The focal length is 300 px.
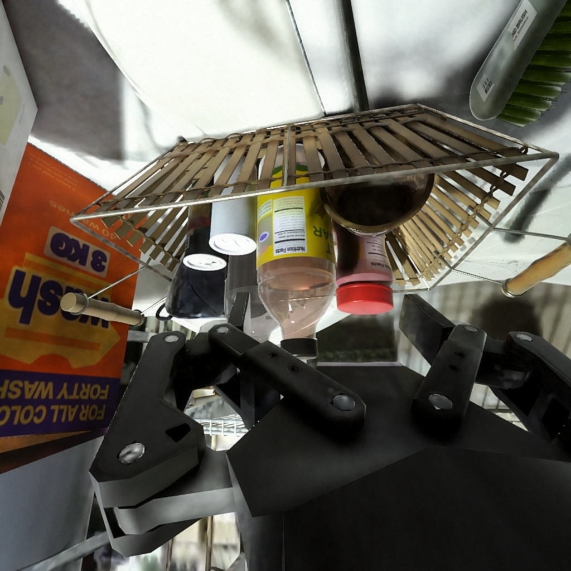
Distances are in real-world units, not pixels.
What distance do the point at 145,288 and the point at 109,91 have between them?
417 millimetres

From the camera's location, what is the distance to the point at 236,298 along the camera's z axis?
0.484 feet

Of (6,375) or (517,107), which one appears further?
(6,375)

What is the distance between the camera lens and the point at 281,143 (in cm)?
26.9

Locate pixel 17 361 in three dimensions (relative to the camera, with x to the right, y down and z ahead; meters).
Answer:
(-0.235, 0.066, 0.259)

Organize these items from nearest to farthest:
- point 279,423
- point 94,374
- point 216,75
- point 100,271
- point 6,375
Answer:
point 279,423
point 216,75
point 6,375
point 94,374
point 100,271

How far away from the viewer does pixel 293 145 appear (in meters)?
0.241

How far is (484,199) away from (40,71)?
0.357 meters

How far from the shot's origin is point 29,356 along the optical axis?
0.267m

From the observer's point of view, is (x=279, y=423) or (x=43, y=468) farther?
(x=43, y=468)

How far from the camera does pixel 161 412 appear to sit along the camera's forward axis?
3.00 inches

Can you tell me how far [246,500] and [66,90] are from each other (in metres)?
0.318

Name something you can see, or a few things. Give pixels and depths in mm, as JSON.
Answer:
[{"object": "basket", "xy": [414, 120], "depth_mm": 233}, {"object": "green bristle brush", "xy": [530, 79], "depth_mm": 207}, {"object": "yellow label bottle", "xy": [293, 231], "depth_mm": 229}]

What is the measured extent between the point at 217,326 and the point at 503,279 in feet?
1.686

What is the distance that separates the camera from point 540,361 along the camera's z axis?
0.104 metres

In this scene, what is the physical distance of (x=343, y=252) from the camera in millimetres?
335

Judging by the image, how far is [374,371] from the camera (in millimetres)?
99

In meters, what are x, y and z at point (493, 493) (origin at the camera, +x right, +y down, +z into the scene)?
(0.027, 0.027, 0.038)
